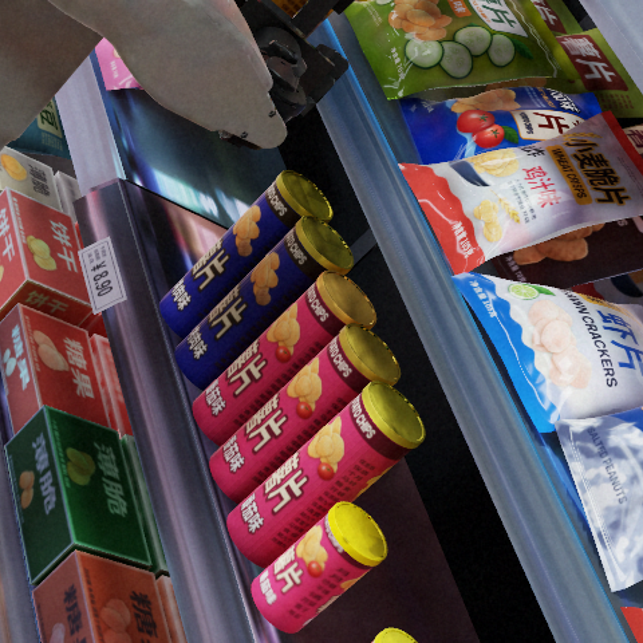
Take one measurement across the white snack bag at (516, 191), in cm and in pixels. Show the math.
Actual size: about 21.2 cm
Edge pixels: (428, 219), (638, 153)
Size in the image = sqrt((638 - 428)^2 + (219 - 153)^2) = 220 px
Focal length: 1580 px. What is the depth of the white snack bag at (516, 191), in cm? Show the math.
Distance = focal length * actual size / size in the image = 1580 * 21.2 / 220 = 152.3 cm
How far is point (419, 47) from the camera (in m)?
1.64
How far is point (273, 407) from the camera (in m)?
1.54
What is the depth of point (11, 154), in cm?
220.8
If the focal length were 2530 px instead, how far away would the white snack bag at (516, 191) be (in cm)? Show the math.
Distance = focal length * actual size / size in the image = 2530 * 21.2 / 220 = 243.8 cm
